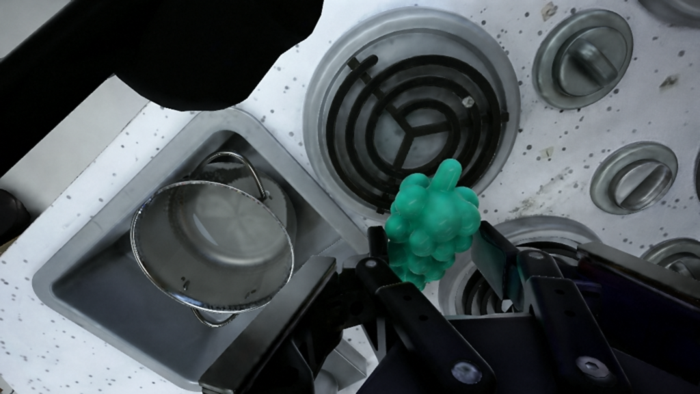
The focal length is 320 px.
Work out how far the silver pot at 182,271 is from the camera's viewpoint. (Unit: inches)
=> 11.7
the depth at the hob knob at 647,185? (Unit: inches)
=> 8.1
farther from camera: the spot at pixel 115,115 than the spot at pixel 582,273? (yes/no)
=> Yes
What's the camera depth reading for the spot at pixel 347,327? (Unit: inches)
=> 4.6
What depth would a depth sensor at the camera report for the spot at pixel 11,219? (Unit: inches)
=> 30.6
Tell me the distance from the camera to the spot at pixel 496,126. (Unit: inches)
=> 7.4
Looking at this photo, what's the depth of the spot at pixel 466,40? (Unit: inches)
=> 6.8
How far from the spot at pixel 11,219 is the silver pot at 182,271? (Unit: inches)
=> 32.3
